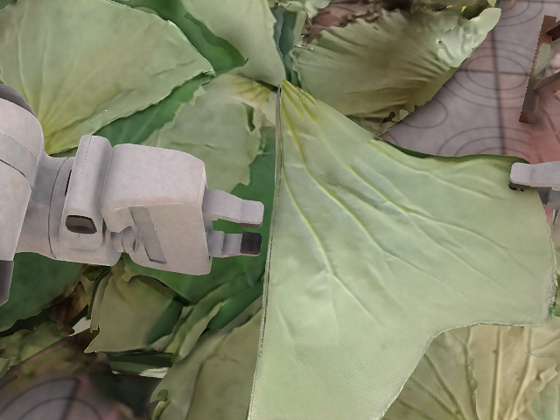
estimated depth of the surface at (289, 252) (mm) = 629
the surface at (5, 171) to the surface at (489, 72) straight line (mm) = 1192
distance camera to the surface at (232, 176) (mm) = 1018
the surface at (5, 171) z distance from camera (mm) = 509
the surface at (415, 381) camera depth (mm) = 824
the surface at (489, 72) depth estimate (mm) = 1495
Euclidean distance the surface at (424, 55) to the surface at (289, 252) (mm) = 994
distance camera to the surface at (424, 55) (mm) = 1511
